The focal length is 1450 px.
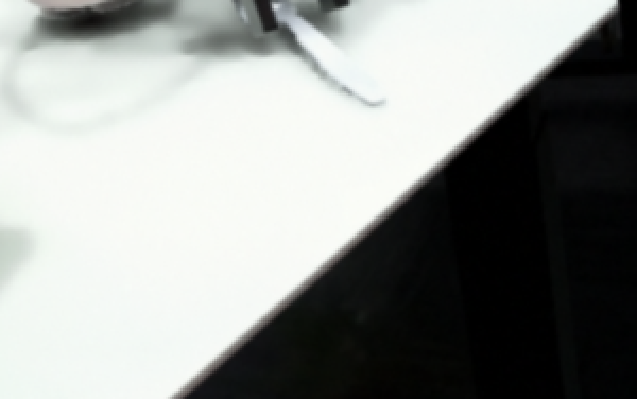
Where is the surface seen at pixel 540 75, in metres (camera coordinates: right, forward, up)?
(0.090, 0.594, 0.050)

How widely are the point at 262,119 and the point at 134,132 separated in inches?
2.17

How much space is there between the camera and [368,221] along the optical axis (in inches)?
20.09

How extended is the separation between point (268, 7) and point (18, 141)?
5.00 inches

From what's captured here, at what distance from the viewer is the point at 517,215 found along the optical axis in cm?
108.2

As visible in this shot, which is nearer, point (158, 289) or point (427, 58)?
point (158, 289)

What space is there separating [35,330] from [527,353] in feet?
2.340

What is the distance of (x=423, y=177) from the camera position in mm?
534

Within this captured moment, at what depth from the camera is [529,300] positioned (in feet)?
3.667

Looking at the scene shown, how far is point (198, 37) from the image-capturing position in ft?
2.254

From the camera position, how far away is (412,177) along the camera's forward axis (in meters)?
0.533

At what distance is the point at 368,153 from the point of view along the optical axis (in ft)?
1.820

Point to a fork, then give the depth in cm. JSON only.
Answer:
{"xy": [368, 94], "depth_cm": 59.3}

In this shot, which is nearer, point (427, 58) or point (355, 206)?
point (355, 206)

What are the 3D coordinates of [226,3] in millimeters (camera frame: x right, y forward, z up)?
(-46, 720, 98)

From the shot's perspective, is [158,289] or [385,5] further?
[385,5]

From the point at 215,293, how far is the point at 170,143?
0.122 meters

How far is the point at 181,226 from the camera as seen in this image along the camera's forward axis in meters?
0.529
